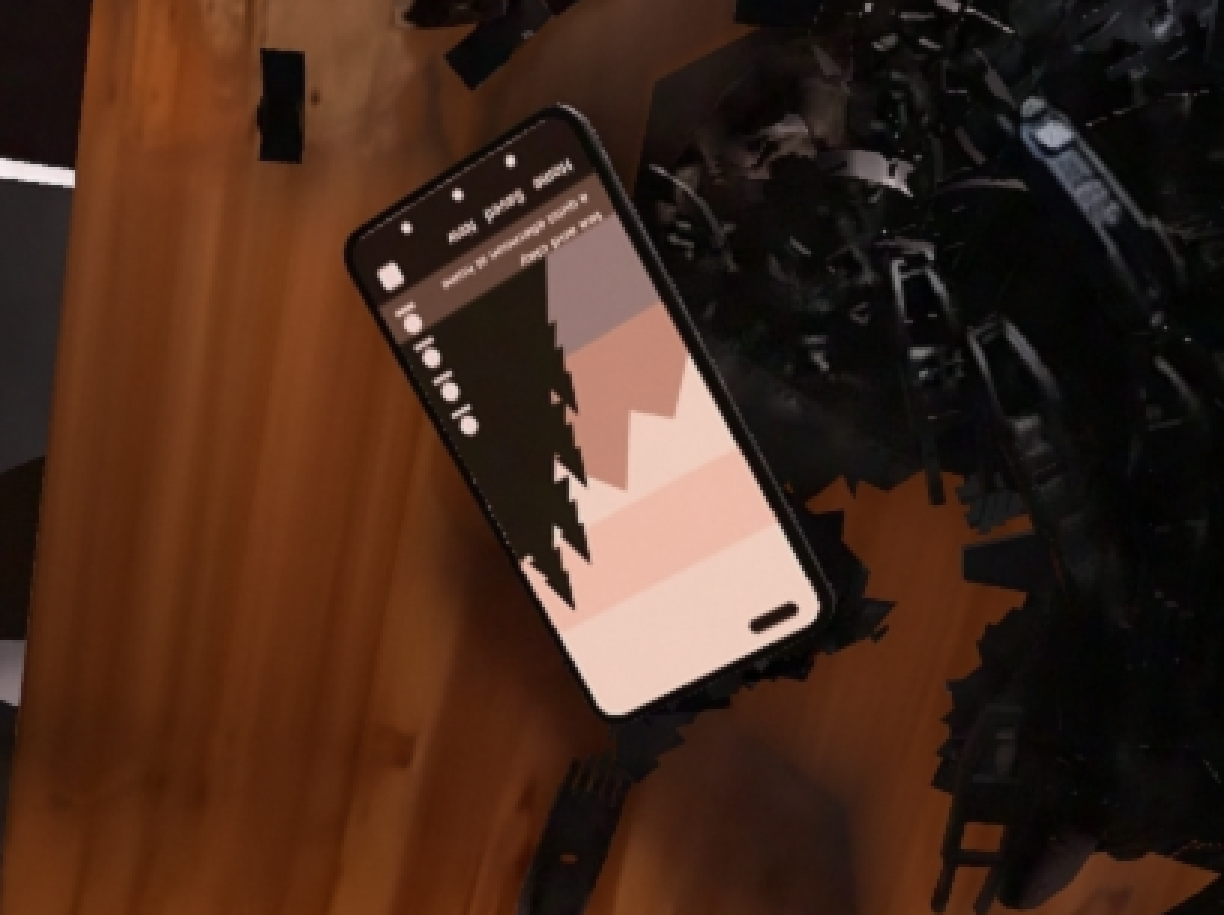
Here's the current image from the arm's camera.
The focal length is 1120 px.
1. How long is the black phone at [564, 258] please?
Around 165mm.
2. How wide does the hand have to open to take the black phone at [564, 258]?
Around 80mm.
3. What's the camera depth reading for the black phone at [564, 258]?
Around 311mm.
